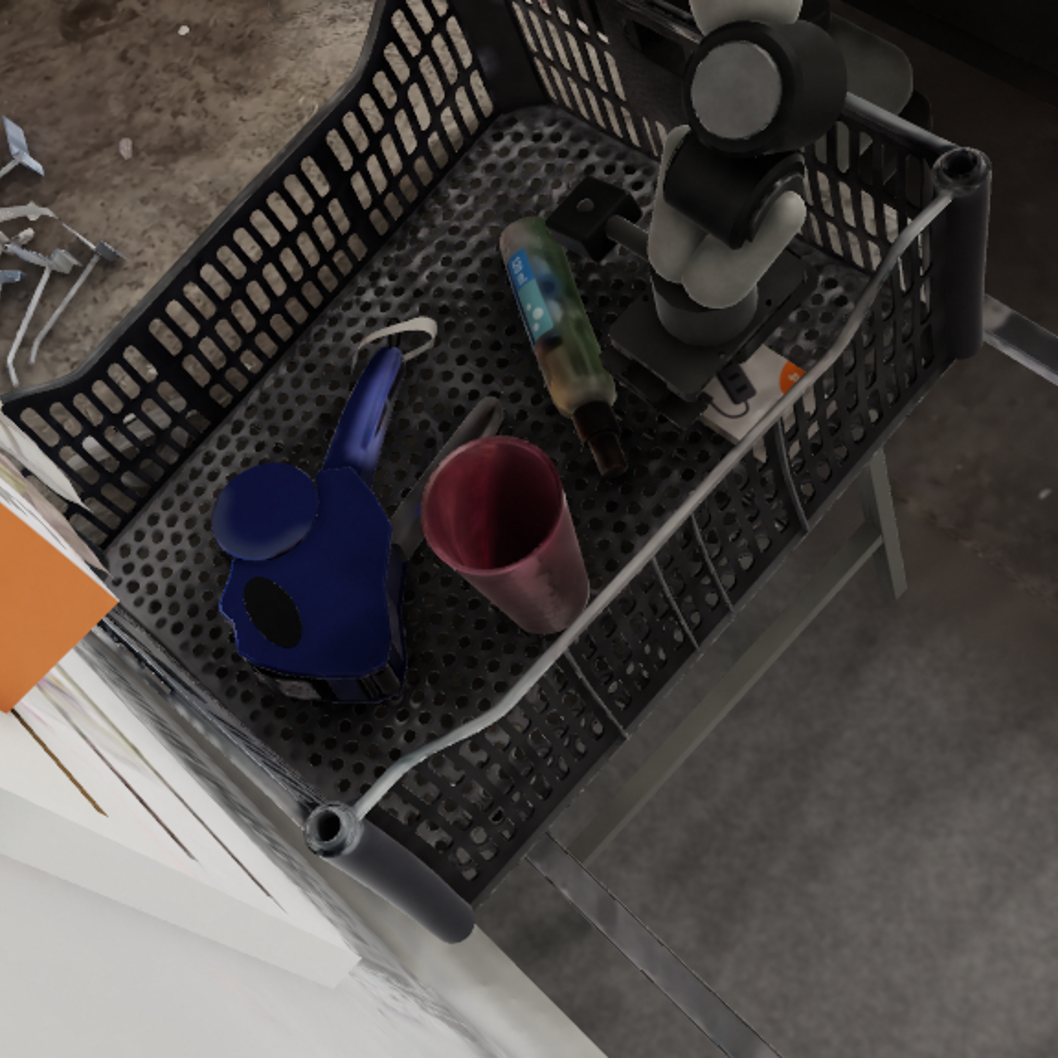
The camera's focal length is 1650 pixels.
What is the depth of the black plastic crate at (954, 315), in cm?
104.4
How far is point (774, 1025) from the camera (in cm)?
157.5
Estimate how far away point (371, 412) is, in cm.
108.9
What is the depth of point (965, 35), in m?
1.858
